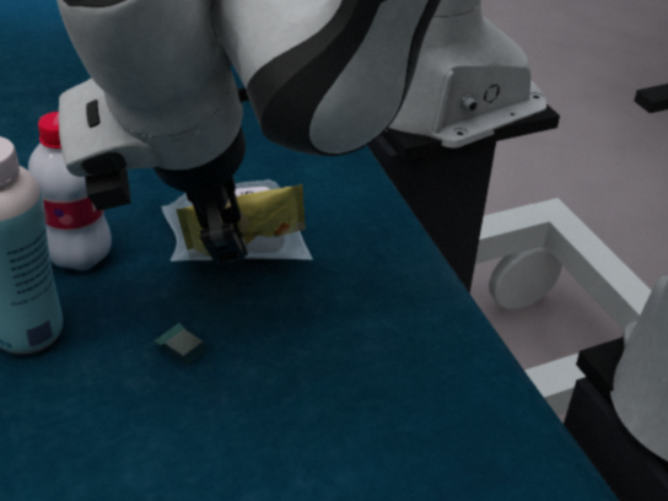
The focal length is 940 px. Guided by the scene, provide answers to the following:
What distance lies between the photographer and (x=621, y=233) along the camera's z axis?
2126mm

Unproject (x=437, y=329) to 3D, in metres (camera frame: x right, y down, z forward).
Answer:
(0.092, 0.070, 0.835)

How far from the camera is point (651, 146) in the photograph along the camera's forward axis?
2.411 meters

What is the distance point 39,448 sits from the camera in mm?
719

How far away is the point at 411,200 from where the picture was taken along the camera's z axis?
3.624ft

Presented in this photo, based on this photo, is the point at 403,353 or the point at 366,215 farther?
the point at 366,215

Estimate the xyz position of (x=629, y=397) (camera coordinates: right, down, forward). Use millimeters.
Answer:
(234, 116, 742)

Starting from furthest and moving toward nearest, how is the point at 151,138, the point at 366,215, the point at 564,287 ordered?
the point at 564,287 → the point at 366,215 → the point at 151,138

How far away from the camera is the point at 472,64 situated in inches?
40.28

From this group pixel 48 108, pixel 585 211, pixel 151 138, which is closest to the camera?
pixel 151 138

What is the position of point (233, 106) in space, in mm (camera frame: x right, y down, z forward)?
(-70, -101, 659)

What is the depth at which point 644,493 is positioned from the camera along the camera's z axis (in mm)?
743

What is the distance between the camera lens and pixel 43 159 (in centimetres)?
80.2

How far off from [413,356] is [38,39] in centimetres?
71.0

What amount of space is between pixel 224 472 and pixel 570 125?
6.447 feet

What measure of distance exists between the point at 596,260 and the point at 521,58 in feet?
2.374

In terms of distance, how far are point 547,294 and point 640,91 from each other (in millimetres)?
889

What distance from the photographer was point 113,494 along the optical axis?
0.690 m

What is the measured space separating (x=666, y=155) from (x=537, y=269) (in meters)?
0.743

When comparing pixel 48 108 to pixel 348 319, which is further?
pixel 48 108

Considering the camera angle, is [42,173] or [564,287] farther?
[564,287]

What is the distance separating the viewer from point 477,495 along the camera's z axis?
0.701m

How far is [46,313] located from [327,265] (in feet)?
0.862
